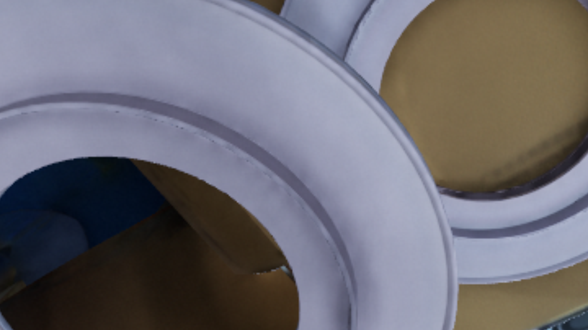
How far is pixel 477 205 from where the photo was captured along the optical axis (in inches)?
8.41

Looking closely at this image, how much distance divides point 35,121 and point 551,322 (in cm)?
27.1

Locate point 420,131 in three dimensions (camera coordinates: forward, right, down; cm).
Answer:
(21.5, 6.1, -1.6)

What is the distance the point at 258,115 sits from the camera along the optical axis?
0.12 meters

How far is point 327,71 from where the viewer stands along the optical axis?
4.36 inches

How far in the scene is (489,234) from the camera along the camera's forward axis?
0.21 m

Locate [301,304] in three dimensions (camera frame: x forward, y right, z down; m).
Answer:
(0.143, 0.003, 0.043)

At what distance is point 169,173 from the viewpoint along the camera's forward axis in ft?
0.81

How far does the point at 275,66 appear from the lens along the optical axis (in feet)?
0.37

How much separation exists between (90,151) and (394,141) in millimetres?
80

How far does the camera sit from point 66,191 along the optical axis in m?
1.21

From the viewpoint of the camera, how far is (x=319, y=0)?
18.3cm

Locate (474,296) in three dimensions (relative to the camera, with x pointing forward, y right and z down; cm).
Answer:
(25.3, 10.2, 7.4)

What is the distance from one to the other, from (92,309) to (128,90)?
0.34 meters

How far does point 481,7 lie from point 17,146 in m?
0.17

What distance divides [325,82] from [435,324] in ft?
0.28

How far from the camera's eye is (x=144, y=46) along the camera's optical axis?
11.3 cm
